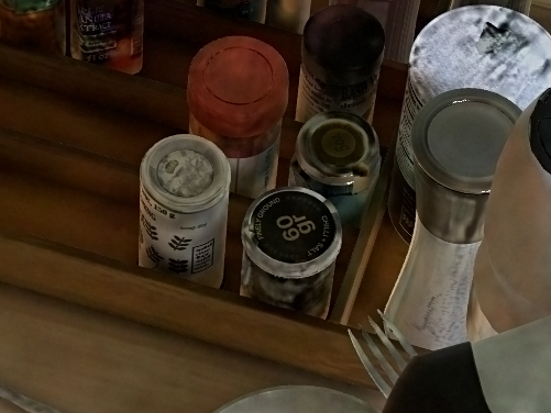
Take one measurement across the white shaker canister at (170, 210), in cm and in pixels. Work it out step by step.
True size: about 4.8 cm
Edges: (139, 209), (227, 212)
Size in pixels = sqrt((227 - 139)^2 + (212 - 209)^2) = 88 px
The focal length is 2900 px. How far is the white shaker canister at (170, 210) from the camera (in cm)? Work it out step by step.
Depth = focal length * true size / size in pixels = 2900 * 4.8 / 88 = 158.2 cm
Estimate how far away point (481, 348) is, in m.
1.181
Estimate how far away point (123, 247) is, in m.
1.676
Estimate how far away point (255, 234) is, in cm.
158.3
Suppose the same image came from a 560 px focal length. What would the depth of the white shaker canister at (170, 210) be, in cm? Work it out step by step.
Depth = focal length * true size / size in pixels = 560 * 4.8 / 88 = 30.5 cm
